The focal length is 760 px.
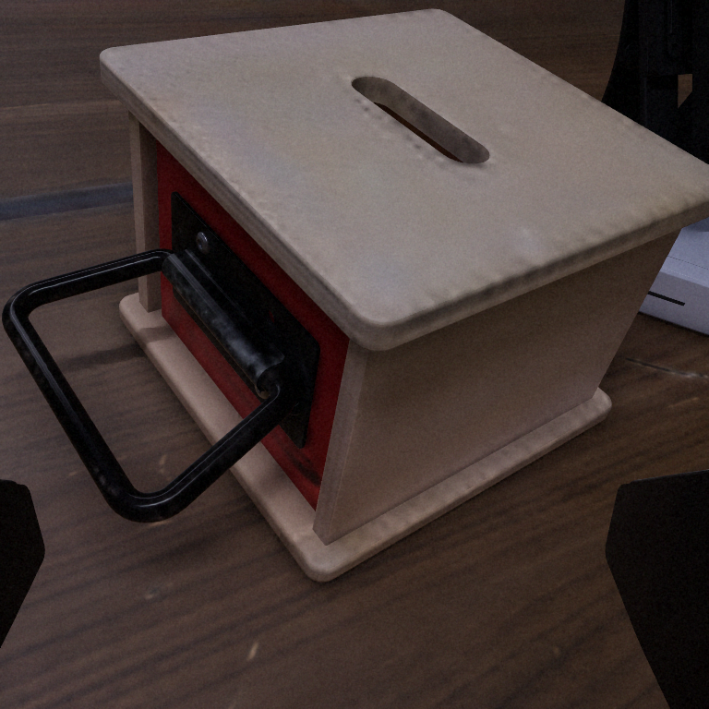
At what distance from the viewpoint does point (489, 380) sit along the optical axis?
0.777 ft

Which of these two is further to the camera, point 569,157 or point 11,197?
point 11,197

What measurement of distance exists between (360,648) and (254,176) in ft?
0.46

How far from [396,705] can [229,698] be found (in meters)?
0.05

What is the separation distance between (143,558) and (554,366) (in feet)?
0.49

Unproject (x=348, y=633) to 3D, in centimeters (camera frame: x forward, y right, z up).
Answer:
(23.2, -0.2, -8.5)

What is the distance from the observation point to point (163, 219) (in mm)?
271

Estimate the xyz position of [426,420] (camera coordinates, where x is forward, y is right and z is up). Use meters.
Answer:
(0.227, 0.021, -0.020)

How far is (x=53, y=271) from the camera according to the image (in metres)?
0.33

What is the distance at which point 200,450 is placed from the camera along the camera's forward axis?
0.897ft

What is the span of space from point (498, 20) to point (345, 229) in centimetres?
53.8

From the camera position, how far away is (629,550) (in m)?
0.09

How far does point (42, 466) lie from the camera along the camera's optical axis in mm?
258

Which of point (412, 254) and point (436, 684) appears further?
point (436, 684)

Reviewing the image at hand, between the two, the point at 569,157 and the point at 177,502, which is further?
the point at 569,157

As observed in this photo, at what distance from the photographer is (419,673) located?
8.90 inches

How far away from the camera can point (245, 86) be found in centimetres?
23.9
